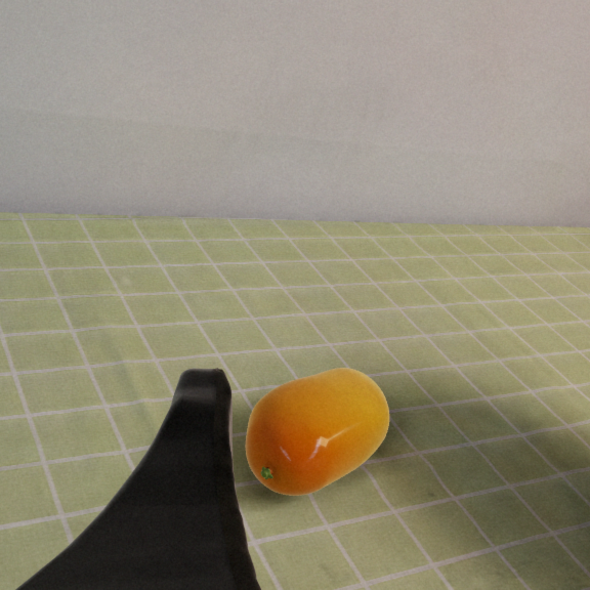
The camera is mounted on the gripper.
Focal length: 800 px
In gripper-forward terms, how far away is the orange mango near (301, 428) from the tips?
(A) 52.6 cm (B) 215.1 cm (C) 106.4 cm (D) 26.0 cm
(D) 26.0 cm
